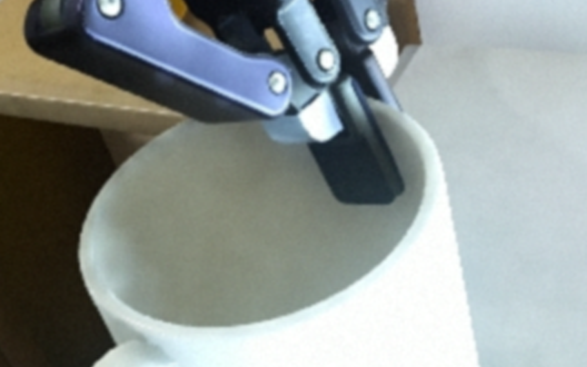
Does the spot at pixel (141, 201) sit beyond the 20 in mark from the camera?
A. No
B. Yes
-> A.
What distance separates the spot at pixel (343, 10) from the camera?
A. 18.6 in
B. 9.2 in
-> B.
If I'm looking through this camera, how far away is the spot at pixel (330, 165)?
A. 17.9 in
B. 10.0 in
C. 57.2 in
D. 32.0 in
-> B.
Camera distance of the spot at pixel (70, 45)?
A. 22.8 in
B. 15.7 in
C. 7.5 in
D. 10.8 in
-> C.
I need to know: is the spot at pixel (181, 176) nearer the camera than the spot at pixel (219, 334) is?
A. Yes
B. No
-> B.
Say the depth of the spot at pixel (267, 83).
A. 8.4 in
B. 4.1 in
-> A.
